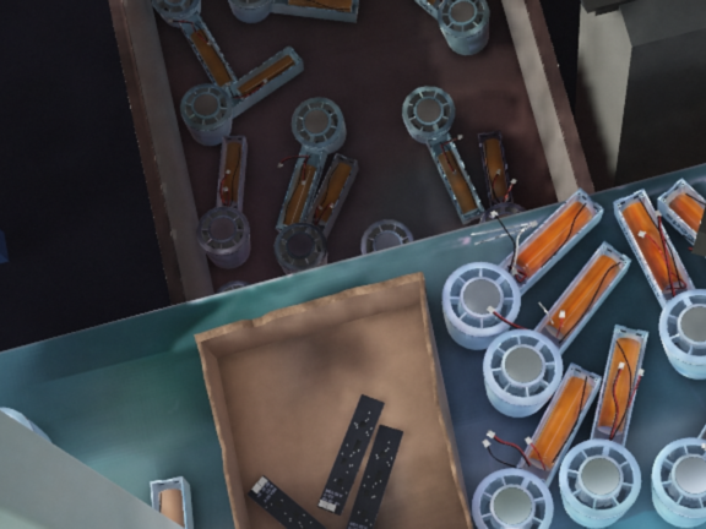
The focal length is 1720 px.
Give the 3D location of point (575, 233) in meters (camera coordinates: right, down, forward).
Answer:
(0.173, -0.024, 1.343)

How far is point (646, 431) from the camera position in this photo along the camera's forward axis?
4.317 ft

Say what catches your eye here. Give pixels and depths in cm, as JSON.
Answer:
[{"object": "handheld fan", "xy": [313, 125], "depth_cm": 191.9}]

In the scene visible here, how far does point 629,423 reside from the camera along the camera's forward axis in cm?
128.4

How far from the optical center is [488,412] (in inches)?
52.47

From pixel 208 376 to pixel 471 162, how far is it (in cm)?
72.9

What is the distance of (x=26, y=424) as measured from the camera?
1304mm

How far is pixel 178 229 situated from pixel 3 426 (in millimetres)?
1197

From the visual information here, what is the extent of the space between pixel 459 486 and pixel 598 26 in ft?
1.698

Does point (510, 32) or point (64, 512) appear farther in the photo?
point (510, 32)

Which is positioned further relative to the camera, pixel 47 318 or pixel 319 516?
pixel 47 318

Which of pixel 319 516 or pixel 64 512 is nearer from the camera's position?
pixel 64 512

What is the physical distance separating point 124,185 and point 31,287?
179 mm

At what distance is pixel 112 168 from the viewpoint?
2.259 m

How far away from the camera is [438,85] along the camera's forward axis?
1.983 meters

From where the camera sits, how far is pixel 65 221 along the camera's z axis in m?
2.245

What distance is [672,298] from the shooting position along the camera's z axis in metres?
1.329

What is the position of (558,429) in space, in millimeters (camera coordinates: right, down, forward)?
(154, 124, 1292)
